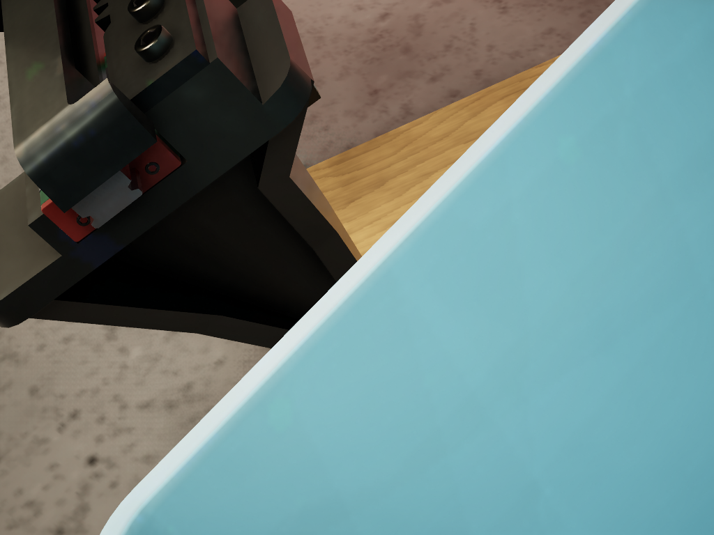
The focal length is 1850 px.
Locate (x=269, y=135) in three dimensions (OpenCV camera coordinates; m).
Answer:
(-0.012, -0.019, 0.262)

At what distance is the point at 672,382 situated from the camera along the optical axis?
0.790 feet

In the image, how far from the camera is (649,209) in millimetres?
231

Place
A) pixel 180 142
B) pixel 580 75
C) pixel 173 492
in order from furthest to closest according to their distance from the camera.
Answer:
pixel 180 142, pixel 580 75, pixel 173 492

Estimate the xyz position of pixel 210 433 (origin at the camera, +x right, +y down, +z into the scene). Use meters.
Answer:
(-0.015, 0.017, 0.193)

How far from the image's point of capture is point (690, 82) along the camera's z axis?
23.2cm

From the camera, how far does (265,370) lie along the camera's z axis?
0.197 metres

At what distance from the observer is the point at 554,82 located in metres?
0.216

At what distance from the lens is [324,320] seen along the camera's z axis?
0.655ft

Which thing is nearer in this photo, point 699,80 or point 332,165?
point 699,80

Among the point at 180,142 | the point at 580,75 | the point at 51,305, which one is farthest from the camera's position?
the point at 51,305

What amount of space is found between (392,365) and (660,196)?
0.046 metres

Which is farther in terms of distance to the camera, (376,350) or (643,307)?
(643,307)

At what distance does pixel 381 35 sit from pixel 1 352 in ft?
0.385

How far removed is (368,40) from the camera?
1.441ft

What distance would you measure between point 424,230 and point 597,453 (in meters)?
0.045

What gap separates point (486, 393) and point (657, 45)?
0.048 metres

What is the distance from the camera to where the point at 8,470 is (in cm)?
37.0

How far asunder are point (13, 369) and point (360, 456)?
0.202 meters

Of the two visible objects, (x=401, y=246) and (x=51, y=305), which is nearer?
(x=401, y=246)

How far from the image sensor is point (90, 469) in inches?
14.22

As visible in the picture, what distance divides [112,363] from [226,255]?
82 millimetres

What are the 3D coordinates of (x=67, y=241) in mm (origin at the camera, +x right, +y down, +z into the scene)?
(-42, -4, 266)
